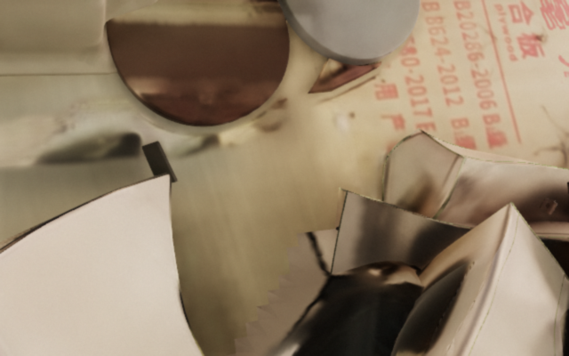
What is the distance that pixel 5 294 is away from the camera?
0.315m

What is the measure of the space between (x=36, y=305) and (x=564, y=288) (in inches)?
16.79

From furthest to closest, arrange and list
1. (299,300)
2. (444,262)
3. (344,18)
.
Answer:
(344,18) > (299,300) > (444,262)

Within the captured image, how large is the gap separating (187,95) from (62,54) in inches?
5.02

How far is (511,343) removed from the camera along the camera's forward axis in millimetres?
402

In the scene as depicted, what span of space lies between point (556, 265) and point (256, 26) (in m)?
0.396

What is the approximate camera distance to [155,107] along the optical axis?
0.597 metres

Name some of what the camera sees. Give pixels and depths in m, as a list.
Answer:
- brown leather offcut (336, 79): 0.673 m

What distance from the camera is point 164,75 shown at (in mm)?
607

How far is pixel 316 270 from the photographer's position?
0.612 metres

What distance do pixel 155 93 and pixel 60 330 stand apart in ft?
1.041

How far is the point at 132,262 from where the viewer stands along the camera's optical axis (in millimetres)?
380

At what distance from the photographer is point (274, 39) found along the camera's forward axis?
2.167ft

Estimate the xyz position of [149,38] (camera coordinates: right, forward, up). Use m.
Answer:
(-0.142, 0.609, 0.146)

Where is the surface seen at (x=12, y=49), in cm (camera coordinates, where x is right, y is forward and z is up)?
(-25.7, 54.7, 12.1)

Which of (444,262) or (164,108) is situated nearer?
(444,262)

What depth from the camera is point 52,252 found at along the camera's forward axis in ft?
1.105

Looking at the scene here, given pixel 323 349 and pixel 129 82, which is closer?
pixel 323 349
